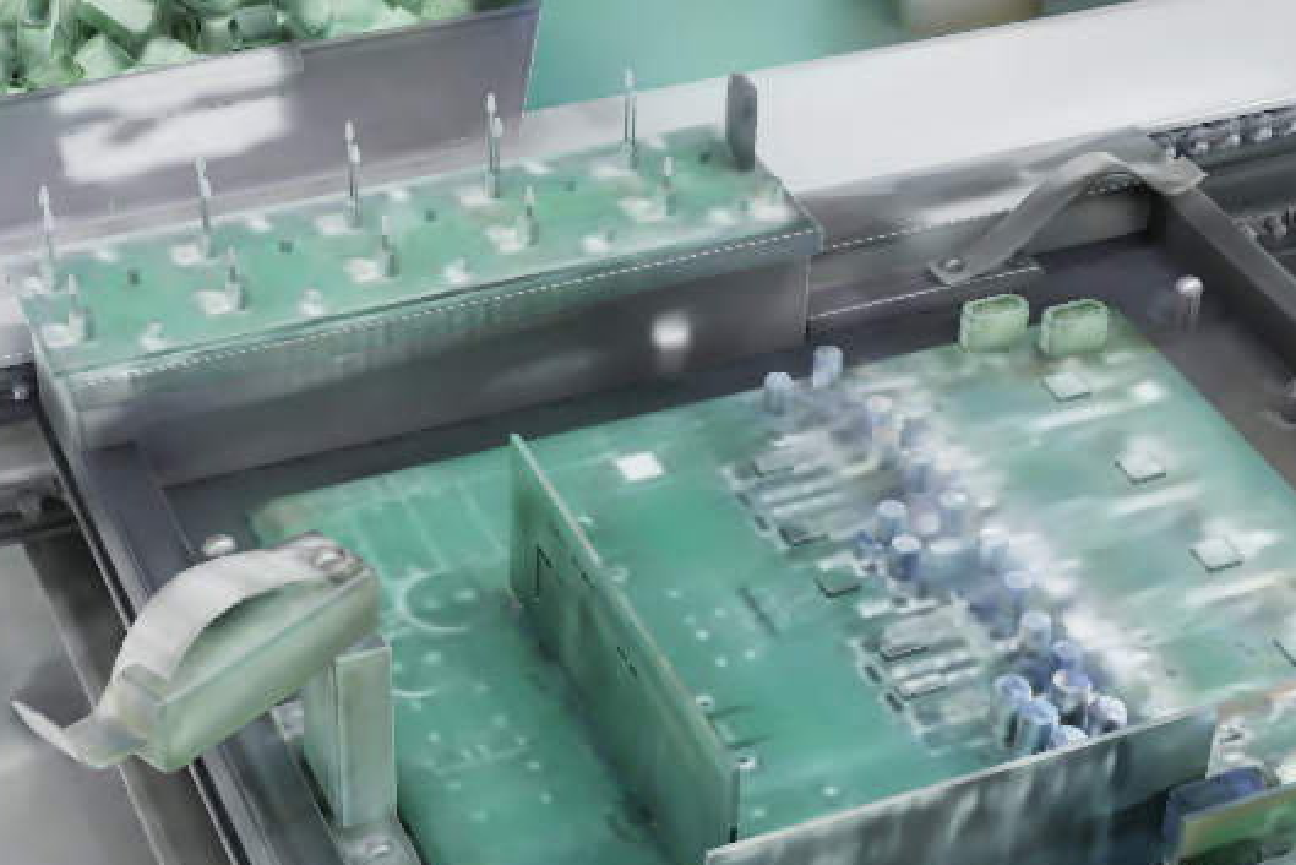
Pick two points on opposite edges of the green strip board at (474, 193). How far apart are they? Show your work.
Physical size ≈ 16.4 cm
Edges: (12, 289), (756, 136)
Size in the image = √((756 - 12)² + (289 - 136)²) = 760 px
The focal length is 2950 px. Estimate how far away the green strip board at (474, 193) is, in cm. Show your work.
Depth = focal length × physical size / size in the image = 2950 × 16.4 / 760 = 63.7 cm
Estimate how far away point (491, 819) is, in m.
0.53
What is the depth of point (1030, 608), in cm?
58.6
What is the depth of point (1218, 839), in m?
0.50
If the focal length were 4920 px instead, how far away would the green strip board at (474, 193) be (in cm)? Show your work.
Depth = focal length × physical size / size in the image = 4920 × 16.4 / 760 = 106.2 cm
